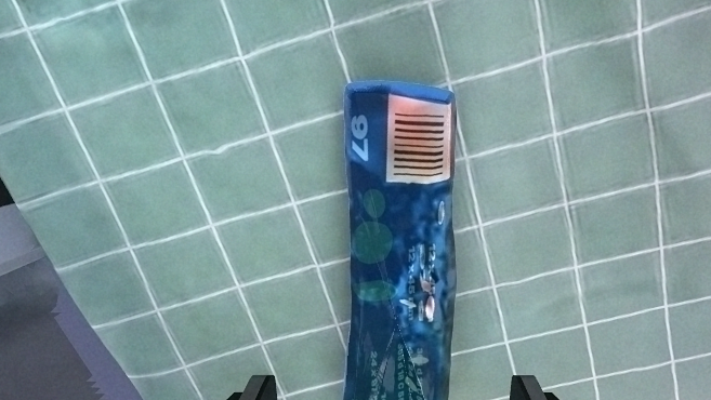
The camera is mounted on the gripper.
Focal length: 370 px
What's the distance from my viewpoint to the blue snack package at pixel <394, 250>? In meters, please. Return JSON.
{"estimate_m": 0.163}
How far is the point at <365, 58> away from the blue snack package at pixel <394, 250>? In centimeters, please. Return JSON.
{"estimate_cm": 9.4}
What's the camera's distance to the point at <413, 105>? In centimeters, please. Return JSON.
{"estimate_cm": 14.8}
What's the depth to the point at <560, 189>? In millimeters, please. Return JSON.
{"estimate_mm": 185}
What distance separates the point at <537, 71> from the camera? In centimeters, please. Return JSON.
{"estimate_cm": 17.0}
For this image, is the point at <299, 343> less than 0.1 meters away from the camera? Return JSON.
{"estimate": false}
